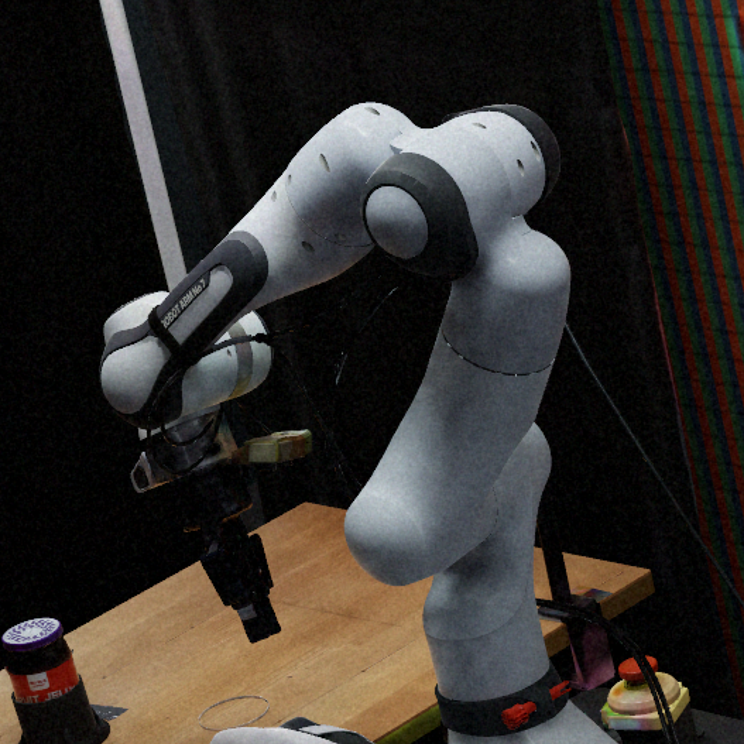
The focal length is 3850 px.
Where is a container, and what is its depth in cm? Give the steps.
Pixel: (34, 665)
Opposite edges: (11, 680), (74, 662)
Apparent size = sqrt((74 - 11)^2 + (680 - 662)^2) = 66 px
Real size ≈ 7.1 cm
Distance = focal length * real size / apparent size = 3850 * 7.1 / 66 = 414.2 cm
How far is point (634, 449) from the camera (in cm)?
432.5
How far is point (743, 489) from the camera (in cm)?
451.7
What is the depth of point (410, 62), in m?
4.319
